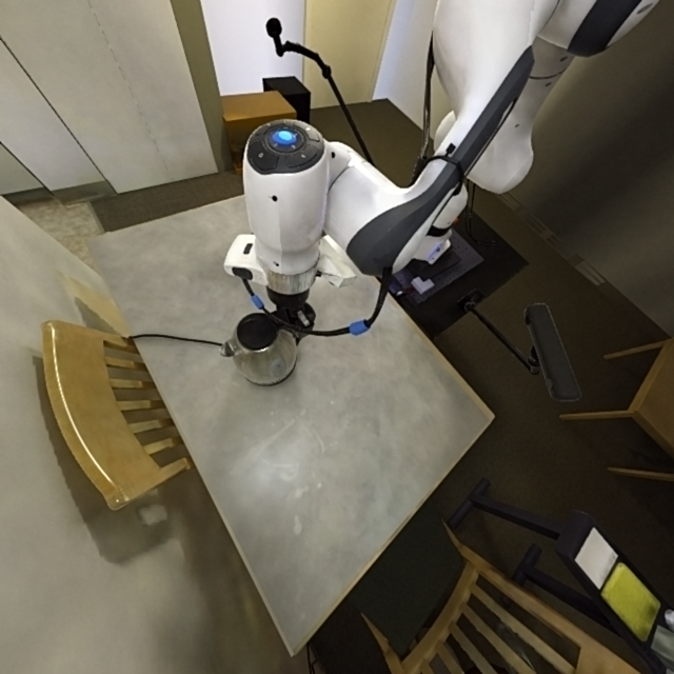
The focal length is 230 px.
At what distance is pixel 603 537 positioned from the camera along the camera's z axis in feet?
2.65

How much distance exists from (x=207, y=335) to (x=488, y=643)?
6.236ft

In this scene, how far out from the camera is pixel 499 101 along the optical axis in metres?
0.22

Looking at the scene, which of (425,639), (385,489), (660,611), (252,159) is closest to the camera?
(252,159)

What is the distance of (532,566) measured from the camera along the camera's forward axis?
3.952 feet

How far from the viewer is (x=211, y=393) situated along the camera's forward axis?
599mm

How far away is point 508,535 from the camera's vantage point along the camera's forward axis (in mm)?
1285

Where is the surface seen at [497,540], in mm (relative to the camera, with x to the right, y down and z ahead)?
(901, 1143, 1264)

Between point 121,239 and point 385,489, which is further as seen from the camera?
point 121,239

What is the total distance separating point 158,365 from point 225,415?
226mm

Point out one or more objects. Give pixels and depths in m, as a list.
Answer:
- electric kettle (258, 334): 0.459 m
- wooden chair (410, 557): 0.780 m

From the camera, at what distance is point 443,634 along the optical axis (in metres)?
0.68

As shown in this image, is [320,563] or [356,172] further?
[320,563]

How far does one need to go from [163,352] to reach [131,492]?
335mm

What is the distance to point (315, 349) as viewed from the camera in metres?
0.70

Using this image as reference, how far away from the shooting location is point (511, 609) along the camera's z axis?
1.16m

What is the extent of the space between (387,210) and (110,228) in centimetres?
218.7

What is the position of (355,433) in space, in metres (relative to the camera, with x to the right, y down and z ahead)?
(0.051, 0.268, 0.627)
